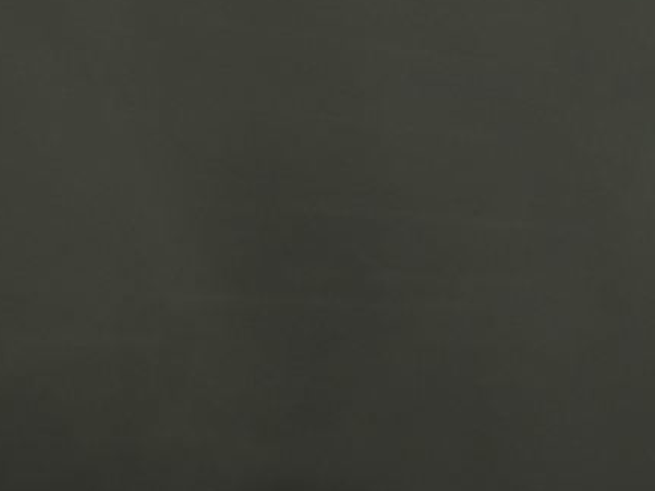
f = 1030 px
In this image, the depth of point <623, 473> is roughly 17 centimetres.
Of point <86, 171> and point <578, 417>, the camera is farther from point <578, 417>.
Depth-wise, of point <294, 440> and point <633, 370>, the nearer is point <294, 440>.
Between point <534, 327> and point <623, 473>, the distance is 3 centimetres.
